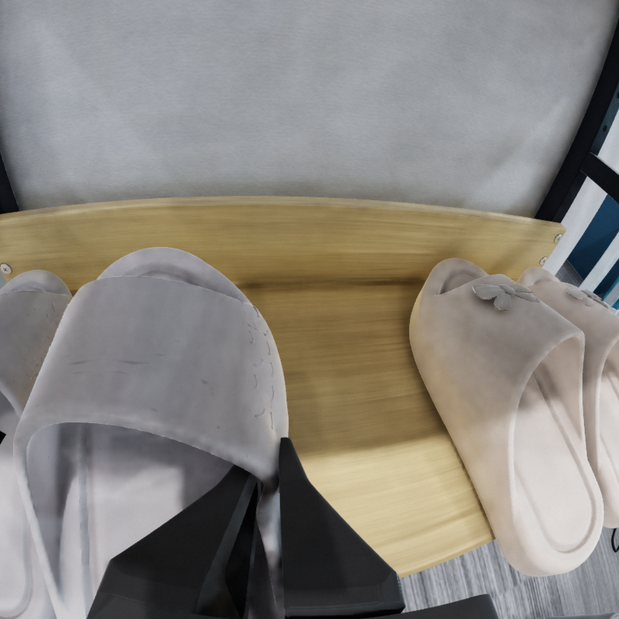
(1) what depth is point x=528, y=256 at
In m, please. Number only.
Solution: 0.334
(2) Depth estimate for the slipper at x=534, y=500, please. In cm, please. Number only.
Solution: 16.0
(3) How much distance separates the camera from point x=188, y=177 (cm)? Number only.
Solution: 24.1
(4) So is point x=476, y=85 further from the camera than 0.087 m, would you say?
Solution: Yes
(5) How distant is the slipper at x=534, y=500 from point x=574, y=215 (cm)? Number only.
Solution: 38.0
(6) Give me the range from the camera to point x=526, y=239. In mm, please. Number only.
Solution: 311
